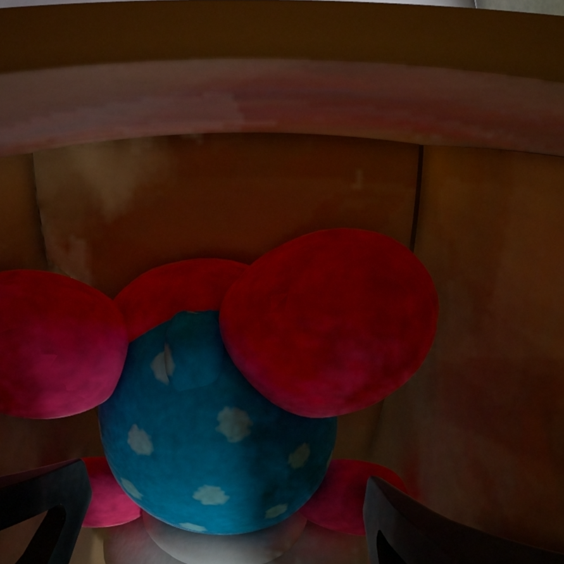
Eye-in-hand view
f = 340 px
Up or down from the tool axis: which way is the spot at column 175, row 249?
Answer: Up
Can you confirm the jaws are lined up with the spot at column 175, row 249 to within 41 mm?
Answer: No
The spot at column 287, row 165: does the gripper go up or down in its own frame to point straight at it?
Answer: Up
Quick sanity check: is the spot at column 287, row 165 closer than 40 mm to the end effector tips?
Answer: No
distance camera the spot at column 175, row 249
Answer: Approx. 99 mm
